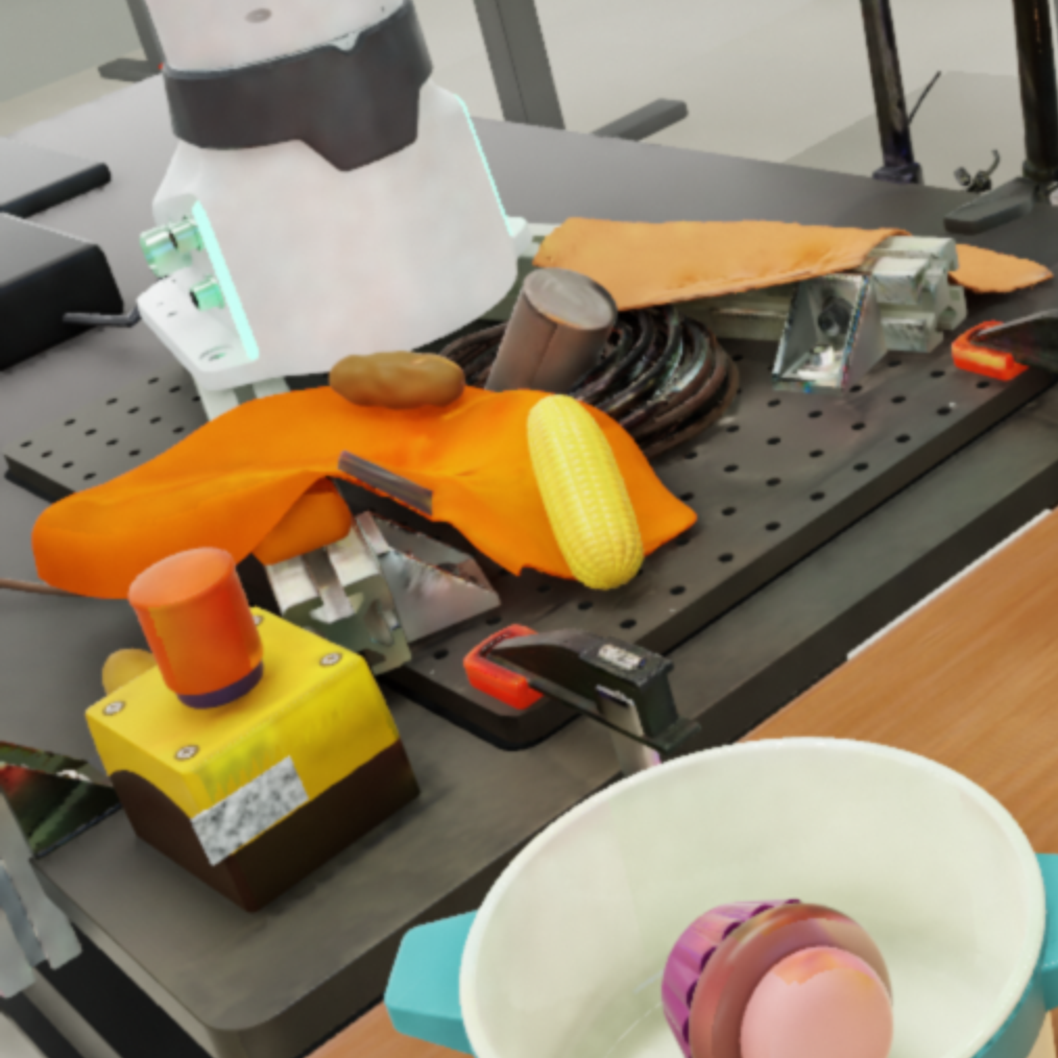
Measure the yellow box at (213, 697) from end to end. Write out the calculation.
Physical size ≈ 11.3 cm
Edges: (131, 582), (330, 859)
Size in pixels = sqrt((330 - 131)^2 + (859 - 582)^2) = 341 px
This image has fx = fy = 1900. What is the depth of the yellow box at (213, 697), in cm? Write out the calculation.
Depth = focal length * physical size / size in pixels = 1900 * 11.3 / 341 = 63.0 cm
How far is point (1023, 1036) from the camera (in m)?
0.371
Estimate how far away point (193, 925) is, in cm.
62.2
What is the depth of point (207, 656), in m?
0.612
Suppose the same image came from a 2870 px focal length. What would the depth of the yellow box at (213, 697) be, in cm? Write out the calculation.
Depth = focal length * physical size / size in pixels = 2870 * 11.3 / 341 = 95.1 cm
